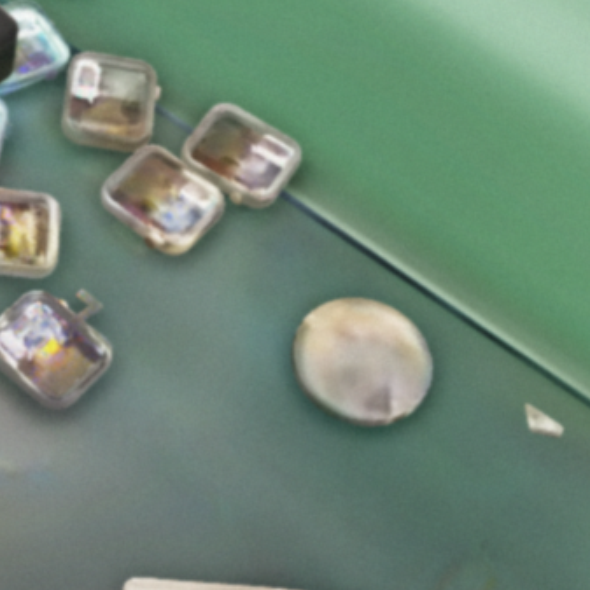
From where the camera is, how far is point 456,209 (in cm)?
95.3

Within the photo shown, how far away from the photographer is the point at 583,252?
0.954 meters

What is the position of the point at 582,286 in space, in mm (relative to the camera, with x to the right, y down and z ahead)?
(119, -4, 945)

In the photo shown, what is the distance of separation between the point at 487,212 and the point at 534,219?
0.021m

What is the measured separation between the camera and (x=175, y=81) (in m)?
0.957

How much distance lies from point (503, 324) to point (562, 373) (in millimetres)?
31

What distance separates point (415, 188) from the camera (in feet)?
3.130

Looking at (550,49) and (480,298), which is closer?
(480,298)

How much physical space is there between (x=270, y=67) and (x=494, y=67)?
10.1 centimetres

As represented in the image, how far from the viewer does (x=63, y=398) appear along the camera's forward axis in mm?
853

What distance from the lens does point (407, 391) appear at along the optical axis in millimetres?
891

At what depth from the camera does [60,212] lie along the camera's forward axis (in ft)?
2.943

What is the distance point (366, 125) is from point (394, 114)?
0.014 meters

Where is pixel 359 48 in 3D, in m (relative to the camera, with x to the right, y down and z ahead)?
(0.028, -0.107, 0.987)

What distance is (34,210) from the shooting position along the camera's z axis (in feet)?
2.959
